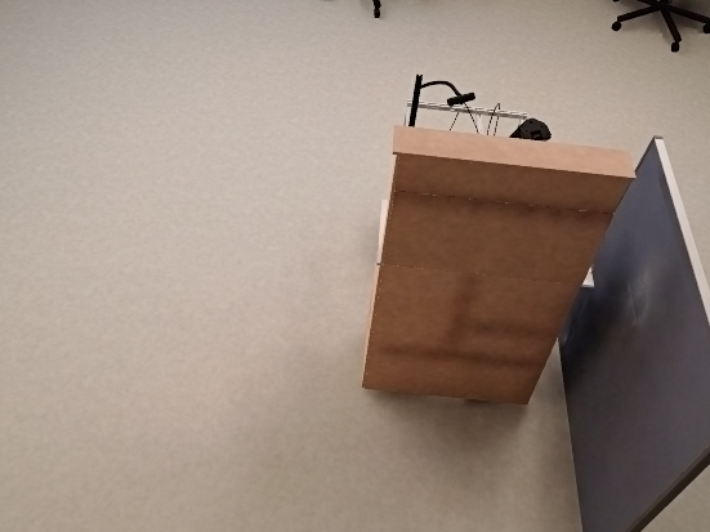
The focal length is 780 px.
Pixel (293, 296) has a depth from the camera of 310 centimetres.
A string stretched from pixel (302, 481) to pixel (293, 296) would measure 79 centimetres.
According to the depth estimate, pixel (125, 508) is 247 centimetres from the camera.
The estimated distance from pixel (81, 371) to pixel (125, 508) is 56 centimetres.
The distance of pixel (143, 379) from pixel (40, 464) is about 43 centimetres.
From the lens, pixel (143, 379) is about 279 centimetres away.
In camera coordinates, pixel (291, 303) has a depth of 307 centimetres.
